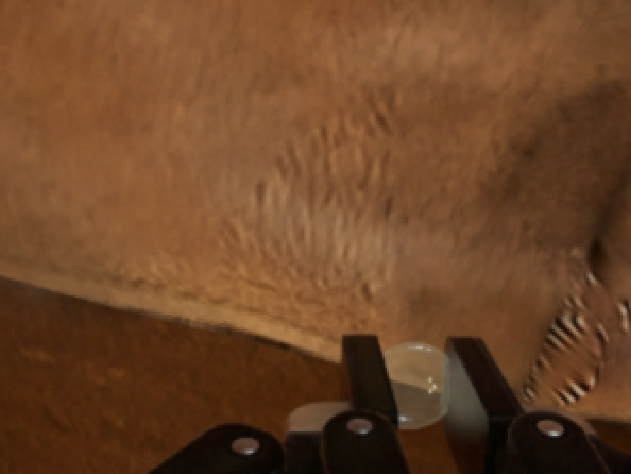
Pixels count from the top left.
The point at <455, 192> and the point at <362, 398>: which is further from the camera? Answer: The point at <455, 192> sits farther back.
How much distance separates the camera from the point at <568, 360>? Round it. Answer: It's 8 inches away.
Along the viewing direction, how far away is the point at <451, 332>? Round it. Answer: It's roughly 8 inches from the lens.
How far are the point at <26, 132> and the point at <362, 398> from each other? Round it. Answer: I get 5 inches.
Looking at this photo, what's the depth of the point at <41, 103>? Round it. Answer: Its depth is about 8 inches.
What depth does the camera see the point at <69, 73> at? Round it. Answer: 7 inches, roughly.
Tell me how far into the scene the point at <26, 132> sits, measured from the camera. Round it. Answer: Maybe 8 inches.
